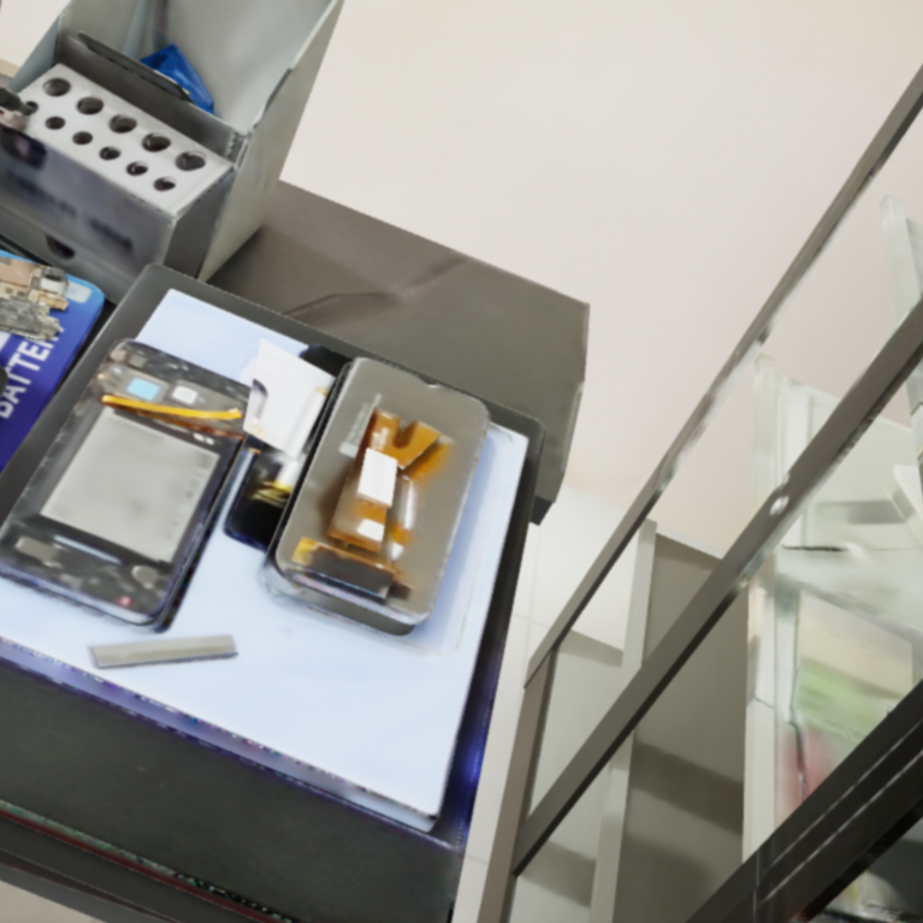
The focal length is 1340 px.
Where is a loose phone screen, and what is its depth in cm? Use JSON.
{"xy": [350, 550], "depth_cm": 57.3}
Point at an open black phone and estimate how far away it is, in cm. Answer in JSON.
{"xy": [136, 508], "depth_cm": 56.4}
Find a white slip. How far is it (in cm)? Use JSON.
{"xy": [294, 379], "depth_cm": 66.6}
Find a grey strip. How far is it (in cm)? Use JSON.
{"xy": [196, 648], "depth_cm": 52.6}
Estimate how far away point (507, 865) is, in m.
1.405
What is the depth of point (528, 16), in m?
1.642
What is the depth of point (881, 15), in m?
1.552
